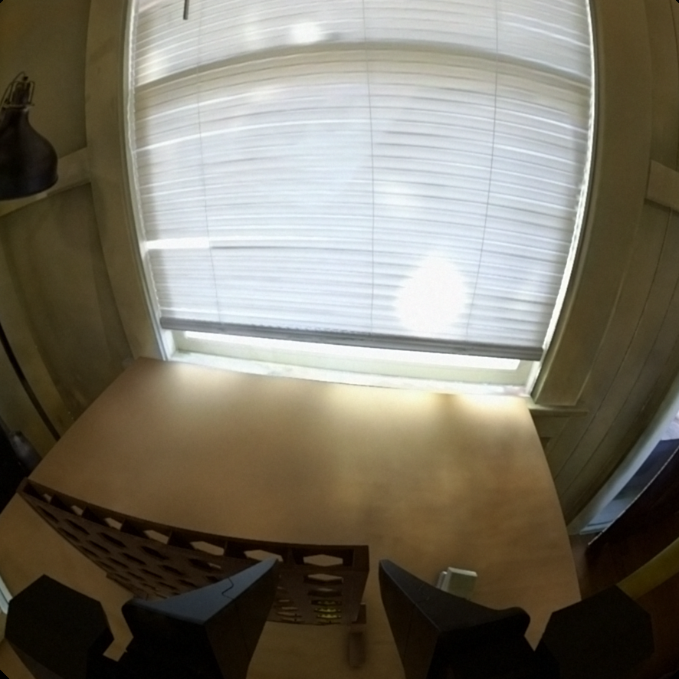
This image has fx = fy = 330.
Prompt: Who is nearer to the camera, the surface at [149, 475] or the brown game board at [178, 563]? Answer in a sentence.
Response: Measured from the camera, the closer of the surface at [149, 475] and the brown game board at [178, 563] is the brown game board at [178, 563].

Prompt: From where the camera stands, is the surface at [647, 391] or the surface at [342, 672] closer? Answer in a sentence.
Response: Out of the surface at [647, 391] and the surface at [342, 672], closest to the camera is the surface at [342, 672].

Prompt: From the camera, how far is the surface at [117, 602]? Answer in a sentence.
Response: The range from the camera to the surface at [117, 602] is 250 millimetres.

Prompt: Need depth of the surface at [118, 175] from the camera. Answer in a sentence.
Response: From the viewpoint of this photo, the surface at [118, 175] is 517 millimetres away.

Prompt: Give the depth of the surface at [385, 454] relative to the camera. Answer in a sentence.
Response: The surface at [385, 454] sits 499 millimetres from the camera.

